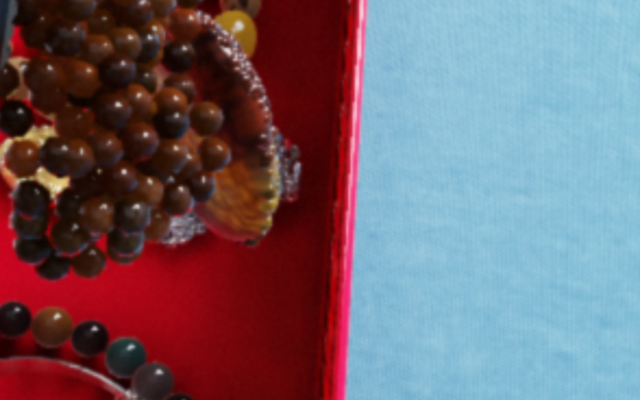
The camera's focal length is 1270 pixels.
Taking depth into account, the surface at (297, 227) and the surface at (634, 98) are 3.7 inches apart.
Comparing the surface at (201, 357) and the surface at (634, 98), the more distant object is the surface at (634, 98).
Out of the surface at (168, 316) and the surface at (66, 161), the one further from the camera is the surface at (168, 316).
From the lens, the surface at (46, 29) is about 5.4 inches away.
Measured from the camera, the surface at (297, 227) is 11.4 inches away.
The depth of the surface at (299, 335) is 10.9 inches.
